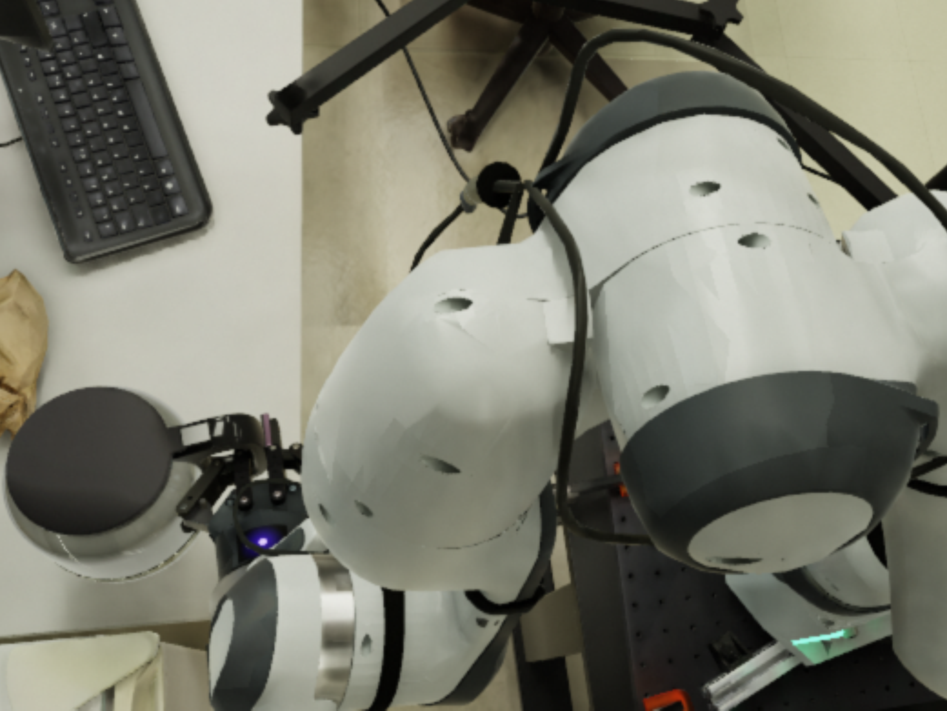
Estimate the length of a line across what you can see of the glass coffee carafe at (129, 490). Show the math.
Actual size: about 16.8 cm
Endpoints: (109, 583), (151, 394)
Size in pixels = sqrt((151 - 109)^2 + (583 - 394)^2) = 194 px
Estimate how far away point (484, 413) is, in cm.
40.1
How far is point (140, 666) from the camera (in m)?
0.91
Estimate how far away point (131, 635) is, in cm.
90.5
